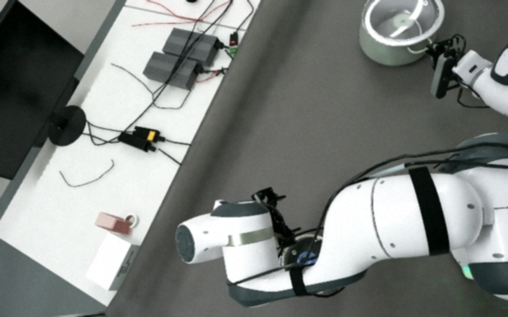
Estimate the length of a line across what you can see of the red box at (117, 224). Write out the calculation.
True size ≈ 13.3 cm
Edges: (97, 219), (132, 229)
Size in pixels = √((132 - 97)² + (229 - 219)²) = 36 px
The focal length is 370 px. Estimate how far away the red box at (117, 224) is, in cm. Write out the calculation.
Distance = focal length × true size / size in pixels = 370 × 13.3 / 36 = 136.7 cm
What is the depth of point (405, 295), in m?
1.059
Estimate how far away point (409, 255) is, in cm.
46.5
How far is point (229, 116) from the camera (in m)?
1.421
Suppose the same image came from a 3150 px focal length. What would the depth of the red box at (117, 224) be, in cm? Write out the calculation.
Distance = focal length × true size / size in pixels = 3150 × 13.3 / 36 = 1163.8 cm
